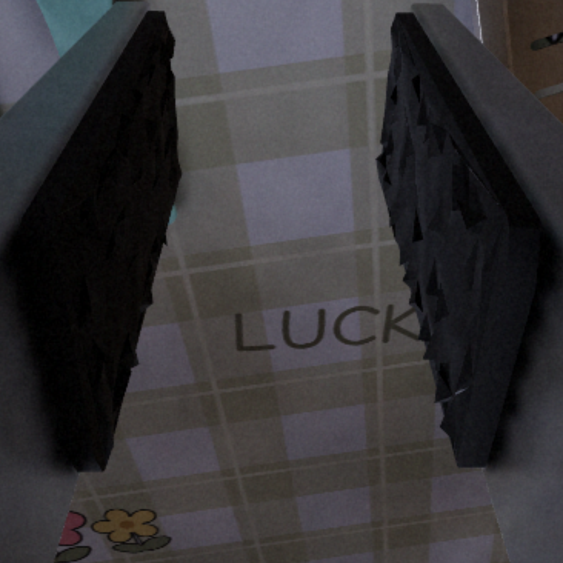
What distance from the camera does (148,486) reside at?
1.059ft

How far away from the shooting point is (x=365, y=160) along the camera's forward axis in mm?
220

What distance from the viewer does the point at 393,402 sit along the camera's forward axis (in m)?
0.30

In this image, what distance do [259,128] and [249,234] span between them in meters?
0.04

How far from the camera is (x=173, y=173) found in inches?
3.47

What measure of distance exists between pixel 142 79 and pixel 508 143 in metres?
0.04

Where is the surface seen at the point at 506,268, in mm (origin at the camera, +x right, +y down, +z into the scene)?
(14, -1, 43)

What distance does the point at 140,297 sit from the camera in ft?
0.22

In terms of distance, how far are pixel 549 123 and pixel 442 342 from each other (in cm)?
1.9

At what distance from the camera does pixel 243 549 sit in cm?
36.6

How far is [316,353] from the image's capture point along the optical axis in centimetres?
27.5

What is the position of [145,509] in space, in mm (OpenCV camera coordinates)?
(-63, 107, 335)

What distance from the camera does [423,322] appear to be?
65 mm

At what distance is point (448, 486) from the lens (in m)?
0.34

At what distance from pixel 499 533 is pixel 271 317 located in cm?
20.7

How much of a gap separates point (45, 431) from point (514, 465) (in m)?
0.03

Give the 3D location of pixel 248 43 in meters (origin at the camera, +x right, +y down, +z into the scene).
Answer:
(-0.009, -0.064, 0.193)
